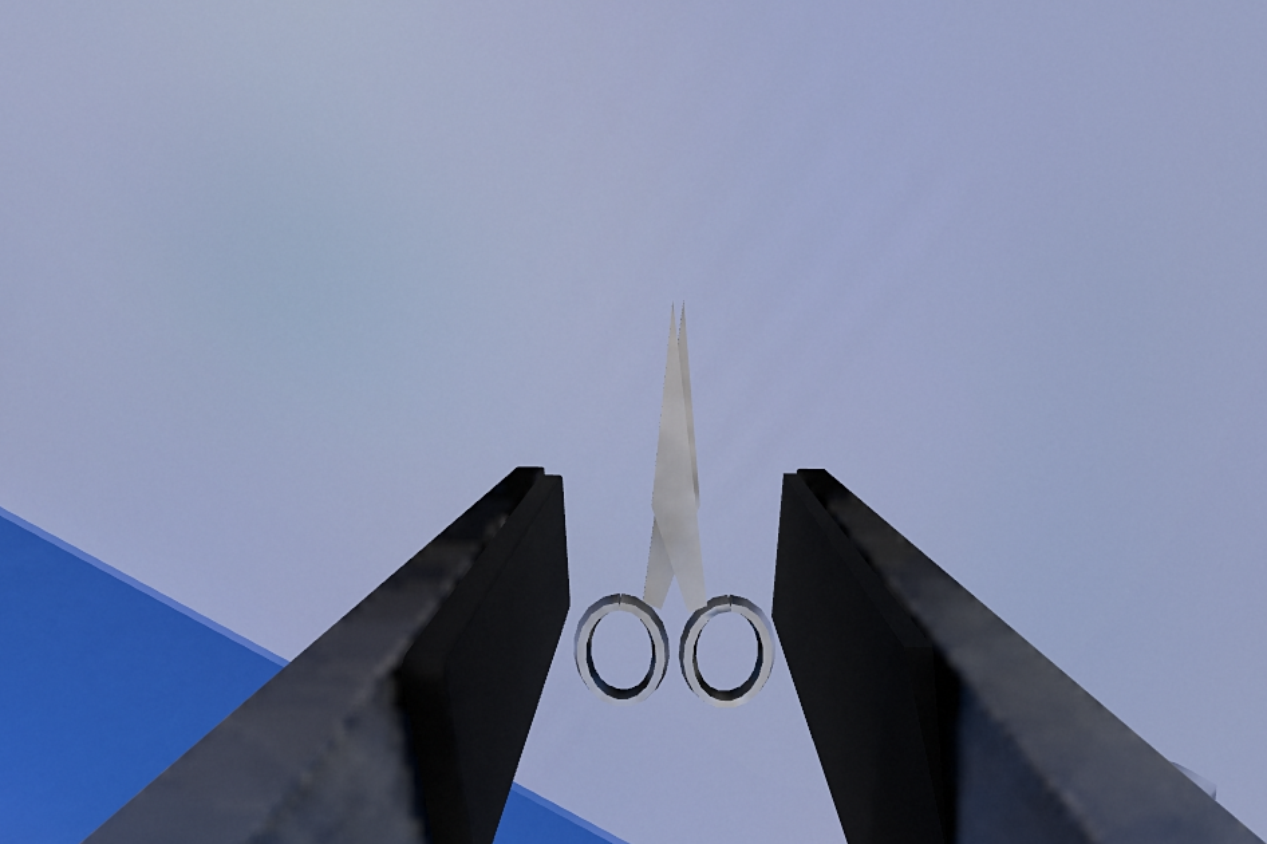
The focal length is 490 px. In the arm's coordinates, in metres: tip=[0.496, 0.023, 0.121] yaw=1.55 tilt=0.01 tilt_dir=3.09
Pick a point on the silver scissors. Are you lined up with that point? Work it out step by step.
Silver scissors: at (671, 529)
Going straight down, the gripper lands at: (668, 489)
Offset right in the image ≈ 0.000 m
Offset up in the image ≈ -0.009 m
Image right, in the arm's axes = (cos(yaw), sin(yaw)) = (cos(1.55), sin(1.55)) = (0.021, 1.000)
Image up, in the arm's axes = (-sin(yaw), cos(yaw)) = (-1.000, 0.021)
Move = offset right × image right + offset up × image up = 0.000 × (0.021, 1.000) + (-0.009) × (-1.000, 0.021) = (0.009, 0.000) m
Goal = tip + move = (0.496, 0.023) + (0.009, 0.000) = (0.505, 0.023) m
Distance to move = √(0.009² + 0.000²) = 0.009 m
Lined up (within 0.02 m)? 0.009 < 0.02, so yes
